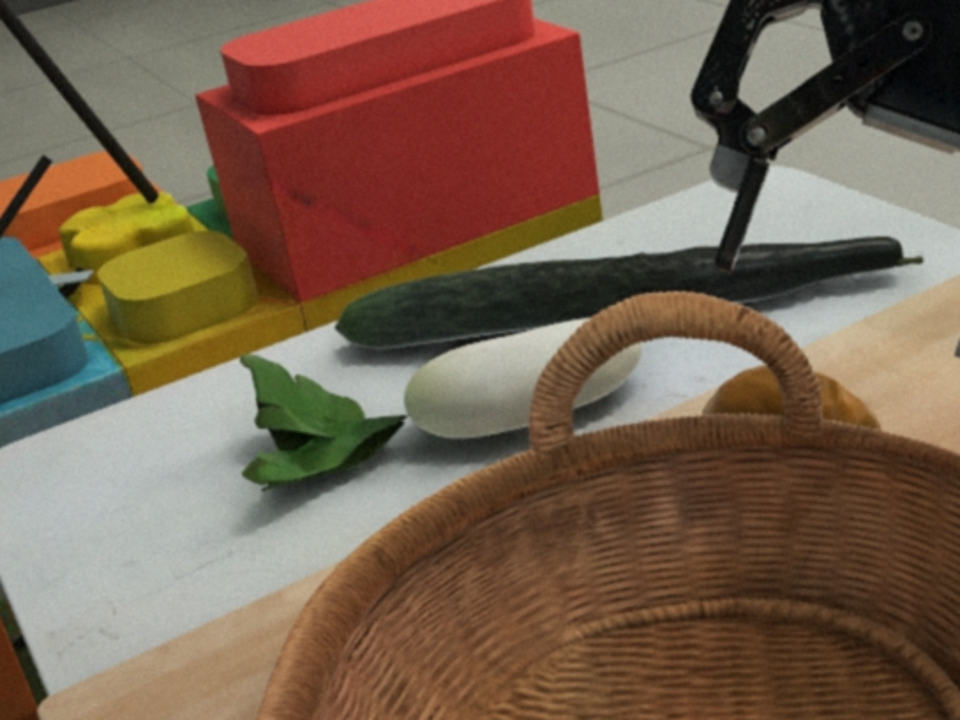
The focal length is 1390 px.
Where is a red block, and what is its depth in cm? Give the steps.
Pixel: (330, 99)
Endpoints: (219, 184), (585, 79)
Apparent size = sqrt((585 - 219)^2 + (184 - 79)^2) = 381 px
Real size: about 33.4 cm
Depth = focal length * real size / apparent size = 1390 * 33.4 / 381 = 121.9 cm
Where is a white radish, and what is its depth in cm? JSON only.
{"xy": [496, 376], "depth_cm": 70.6}
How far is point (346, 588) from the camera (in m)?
0.494
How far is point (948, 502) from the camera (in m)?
0.503
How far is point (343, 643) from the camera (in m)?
0.483
